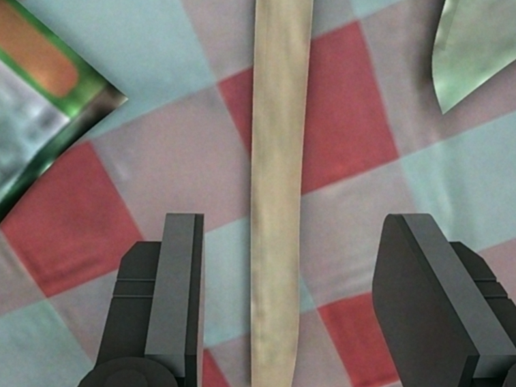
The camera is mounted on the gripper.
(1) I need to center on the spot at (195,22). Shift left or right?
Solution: left
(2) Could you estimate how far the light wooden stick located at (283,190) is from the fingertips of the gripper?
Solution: approximately 2.3 in
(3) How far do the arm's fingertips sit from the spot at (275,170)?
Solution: approximately 2.3 in
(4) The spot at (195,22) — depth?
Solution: approximately 6.2 in
